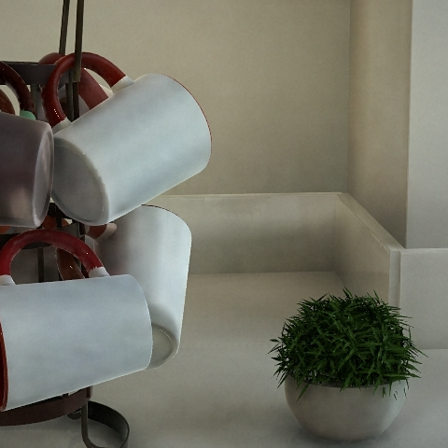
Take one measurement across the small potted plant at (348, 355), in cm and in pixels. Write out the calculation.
Actual span ≈ 12.5 cm
Edge pixels: (302, 427), (383, 302)
Apparent span = √((383 - 302)² + (427 - 302)²) = 149 px
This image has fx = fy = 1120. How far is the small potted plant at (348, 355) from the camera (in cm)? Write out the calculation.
Depth = focal length · actual span / apparent span = 1120 · 12.5 / 149 = 94.0 cm
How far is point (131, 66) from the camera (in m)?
1.442
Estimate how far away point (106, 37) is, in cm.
143.3
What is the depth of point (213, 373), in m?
1.098
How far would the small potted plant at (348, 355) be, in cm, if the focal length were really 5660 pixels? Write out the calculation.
Depth = focal length · actual span / apparent span = 5660 · 12.5 / 149 = 474.8 cm
